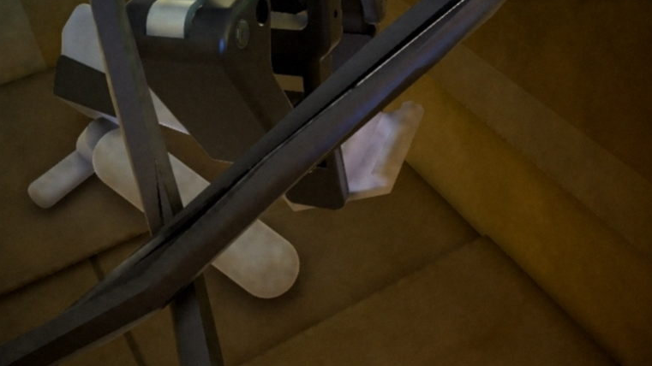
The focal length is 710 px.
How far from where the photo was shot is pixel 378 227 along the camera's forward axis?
0.374 m

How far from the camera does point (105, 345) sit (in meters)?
0.333

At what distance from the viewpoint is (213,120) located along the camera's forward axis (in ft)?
0.557

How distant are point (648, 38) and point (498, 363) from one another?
0.155 m

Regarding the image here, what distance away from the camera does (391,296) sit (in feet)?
1.108

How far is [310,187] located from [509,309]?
14.3cm

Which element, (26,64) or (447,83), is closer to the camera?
(447,83)

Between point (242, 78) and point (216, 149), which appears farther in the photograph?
point (216, 149)

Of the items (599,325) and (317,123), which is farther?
(599,325)

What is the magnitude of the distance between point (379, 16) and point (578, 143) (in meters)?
0.088

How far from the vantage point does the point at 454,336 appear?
0.321 meters

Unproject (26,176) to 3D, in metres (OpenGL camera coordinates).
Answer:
(-0.172, 0.004, -0.409)

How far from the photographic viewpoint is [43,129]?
0.438m

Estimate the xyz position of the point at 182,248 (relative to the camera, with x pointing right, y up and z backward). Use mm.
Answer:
(-19, -9, -96)

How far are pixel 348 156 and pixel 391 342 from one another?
115mm

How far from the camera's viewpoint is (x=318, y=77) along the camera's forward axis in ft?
0.633

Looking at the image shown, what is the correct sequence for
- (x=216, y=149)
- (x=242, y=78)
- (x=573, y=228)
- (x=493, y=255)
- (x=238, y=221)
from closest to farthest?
(x=238, y=221) < (x=242, y=78) < (x=216, y=149) < (x=573, y=228) < (x=493, y=255)

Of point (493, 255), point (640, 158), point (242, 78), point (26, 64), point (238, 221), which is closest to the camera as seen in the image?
point (238, 221)

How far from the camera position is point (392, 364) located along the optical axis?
0.312m

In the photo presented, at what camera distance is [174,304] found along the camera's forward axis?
10.0 cm

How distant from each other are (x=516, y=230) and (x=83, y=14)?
26.5 centimetres

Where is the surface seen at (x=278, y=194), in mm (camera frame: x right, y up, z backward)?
(-7, -2, -97)

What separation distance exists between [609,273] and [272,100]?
186mm
